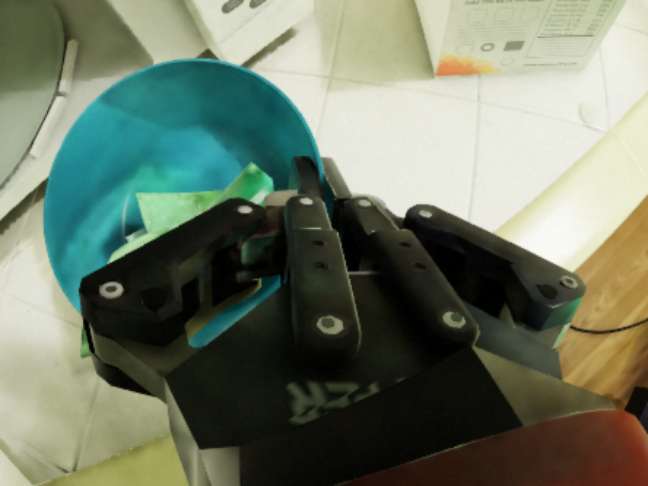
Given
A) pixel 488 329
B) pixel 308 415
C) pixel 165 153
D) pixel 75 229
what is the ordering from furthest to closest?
pixel 165 153 > pixel 75 229 > pixel 488 329 > pixel 308 415

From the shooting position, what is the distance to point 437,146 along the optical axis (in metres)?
0.287

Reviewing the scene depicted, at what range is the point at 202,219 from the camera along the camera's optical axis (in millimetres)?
112

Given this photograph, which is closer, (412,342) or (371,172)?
(412,342)

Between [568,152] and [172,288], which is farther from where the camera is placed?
[568,152]

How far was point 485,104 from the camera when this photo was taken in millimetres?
291

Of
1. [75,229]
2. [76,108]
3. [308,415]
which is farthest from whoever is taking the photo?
[76,108]

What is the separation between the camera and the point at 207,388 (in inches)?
2.84

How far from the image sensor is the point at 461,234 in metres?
0.124

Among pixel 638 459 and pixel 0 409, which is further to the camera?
pixel 0 409

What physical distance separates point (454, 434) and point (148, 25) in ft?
0.877

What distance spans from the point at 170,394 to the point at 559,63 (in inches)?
13.00

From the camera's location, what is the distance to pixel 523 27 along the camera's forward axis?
0.238 meters

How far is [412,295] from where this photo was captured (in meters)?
0.091

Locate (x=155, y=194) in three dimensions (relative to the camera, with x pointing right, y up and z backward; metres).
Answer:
(-0.068, 0.019, -0.168)

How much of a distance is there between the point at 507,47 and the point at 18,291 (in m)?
0.402

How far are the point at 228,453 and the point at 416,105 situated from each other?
0.920 feet

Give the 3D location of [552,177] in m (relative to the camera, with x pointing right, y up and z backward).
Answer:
(0.160, 0.040, -0.278)

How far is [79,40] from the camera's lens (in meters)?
0.275

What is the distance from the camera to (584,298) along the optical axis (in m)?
1.125

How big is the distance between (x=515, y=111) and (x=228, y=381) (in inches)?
11.34

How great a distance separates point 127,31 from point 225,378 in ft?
0.946

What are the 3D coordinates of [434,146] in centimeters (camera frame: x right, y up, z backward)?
(7.5, 6.2, -28.7)
